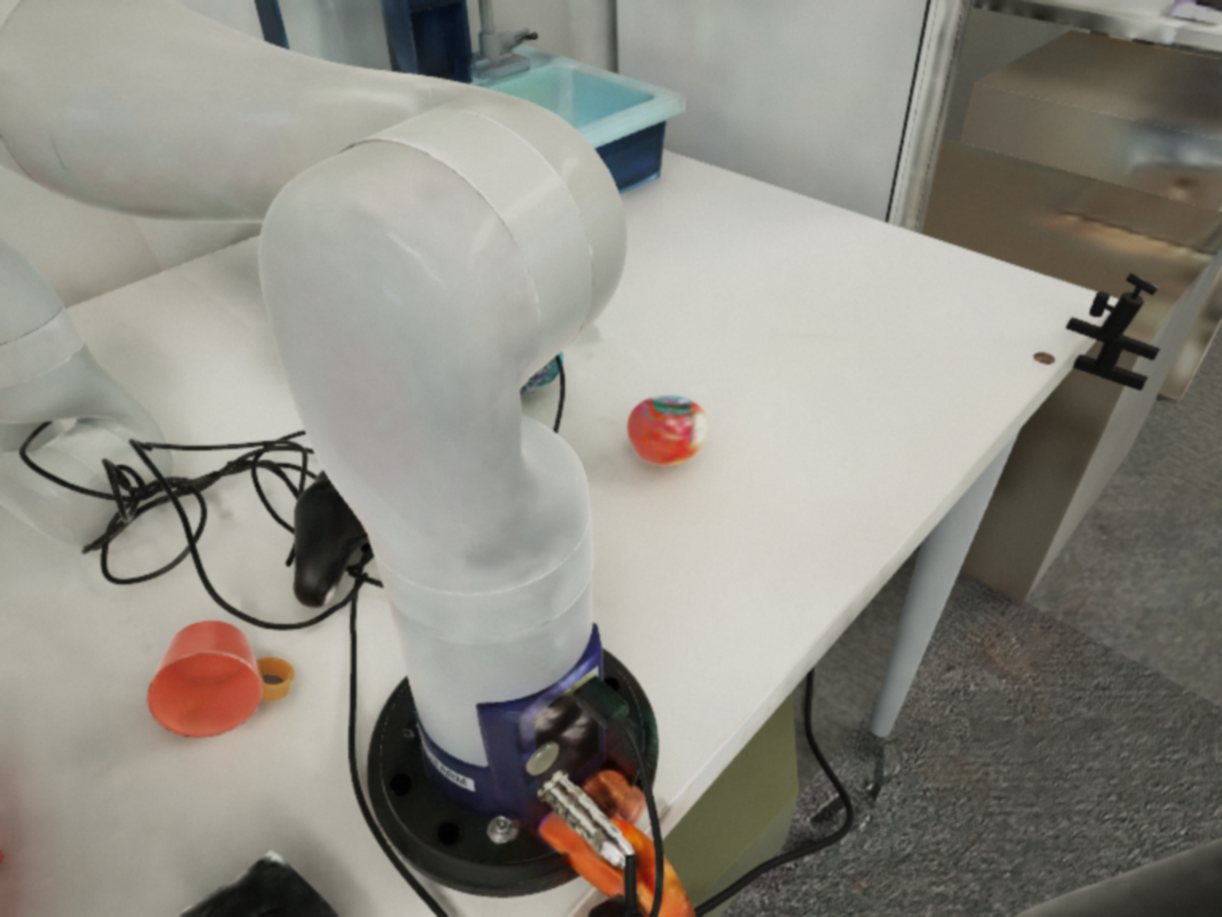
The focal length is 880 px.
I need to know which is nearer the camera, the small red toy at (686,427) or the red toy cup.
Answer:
The red toy cup.
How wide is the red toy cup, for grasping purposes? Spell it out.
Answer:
Sixty-one millimetres.
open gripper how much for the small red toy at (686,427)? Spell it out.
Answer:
Sixty-one millimetres.
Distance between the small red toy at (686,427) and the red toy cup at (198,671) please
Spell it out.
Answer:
Three hundred sixty-one millimetres.
